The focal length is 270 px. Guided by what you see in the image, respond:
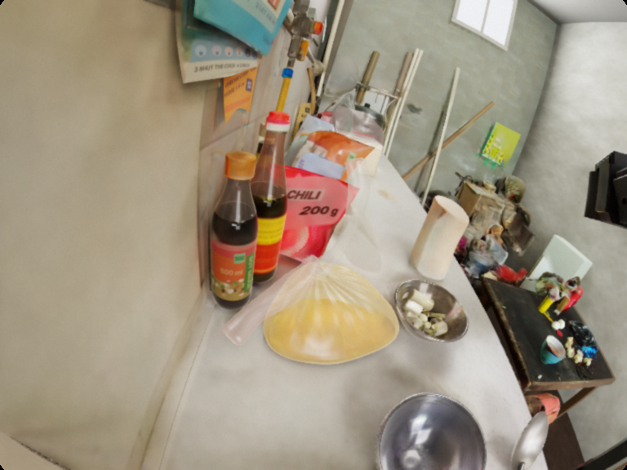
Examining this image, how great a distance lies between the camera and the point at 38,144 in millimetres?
64

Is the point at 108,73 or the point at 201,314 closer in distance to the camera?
the point at 108,73

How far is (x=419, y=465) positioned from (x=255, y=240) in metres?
0.37

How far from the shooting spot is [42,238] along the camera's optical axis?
0.08 metres

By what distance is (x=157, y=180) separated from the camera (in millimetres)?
182

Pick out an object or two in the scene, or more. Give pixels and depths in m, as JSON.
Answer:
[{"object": "dark bottle", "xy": [227, 277], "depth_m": 0.347}, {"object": "steel bowl", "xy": [451, 308], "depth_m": 0.451}, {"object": "beige column", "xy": [442, 234], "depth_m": 0.534}]

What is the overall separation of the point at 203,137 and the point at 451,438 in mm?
462

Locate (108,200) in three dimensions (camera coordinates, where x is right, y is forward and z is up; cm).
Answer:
(-12.2, 12.6, 2.1)

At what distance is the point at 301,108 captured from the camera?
1.10 meters

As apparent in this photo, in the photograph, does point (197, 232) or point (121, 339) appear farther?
point (197, 232)

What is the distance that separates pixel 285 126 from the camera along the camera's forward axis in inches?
13.09

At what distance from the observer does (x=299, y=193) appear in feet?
1.42

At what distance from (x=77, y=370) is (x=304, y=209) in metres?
0.39

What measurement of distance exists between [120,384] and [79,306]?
9.0 centimetres

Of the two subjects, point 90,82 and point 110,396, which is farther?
point 110,396

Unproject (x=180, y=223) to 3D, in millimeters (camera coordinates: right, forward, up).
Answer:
(-134, 246, 11)

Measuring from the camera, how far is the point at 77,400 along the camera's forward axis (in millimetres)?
96

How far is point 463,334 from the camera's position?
14.75 inches
